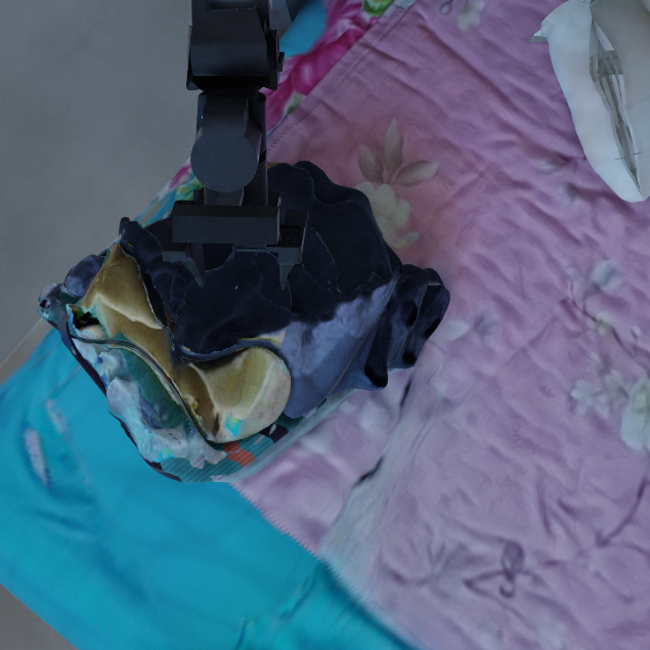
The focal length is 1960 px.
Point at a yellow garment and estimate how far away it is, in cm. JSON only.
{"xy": [222, 402], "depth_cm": 194.2}
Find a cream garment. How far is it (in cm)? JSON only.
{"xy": [632, 72], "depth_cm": 204.5}
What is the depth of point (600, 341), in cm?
213.0
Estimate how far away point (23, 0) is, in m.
2.71
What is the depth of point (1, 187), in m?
2.68
